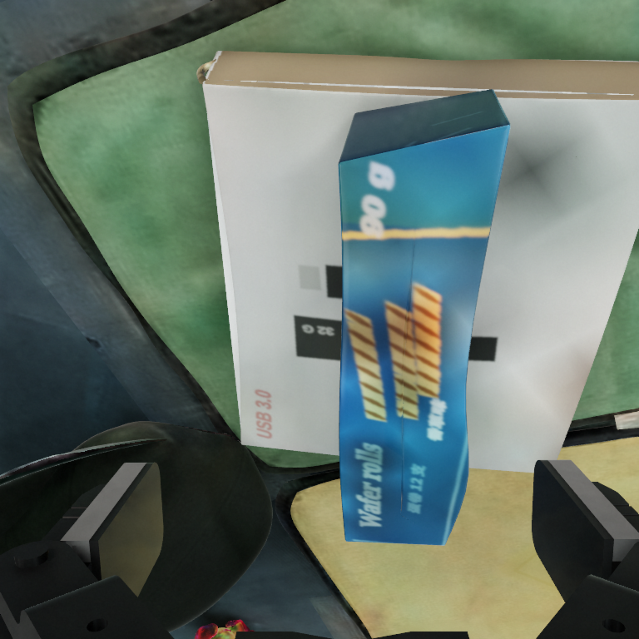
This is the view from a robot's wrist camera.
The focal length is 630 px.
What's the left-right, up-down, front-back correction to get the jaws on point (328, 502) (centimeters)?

Left: 0.7 cm, down: 13.9 cm, forward: 27.4 cm.

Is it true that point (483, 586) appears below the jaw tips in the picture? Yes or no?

Yes.

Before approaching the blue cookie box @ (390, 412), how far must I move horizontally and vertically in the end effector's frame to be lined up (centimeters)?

Right: 2.0 cm, down: 1.6 cm.

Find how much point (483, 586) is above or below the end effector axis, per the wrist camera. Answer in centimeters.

Down: 22.4 cm.

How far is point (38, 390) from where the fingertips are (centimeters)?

Roughly 31.5 cm.

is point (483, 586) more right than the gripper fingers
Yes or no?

Yes.

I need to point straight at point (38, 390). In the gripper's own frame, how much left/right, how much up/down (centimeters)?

Left: 19.2 cm, down: 5.0 cm.

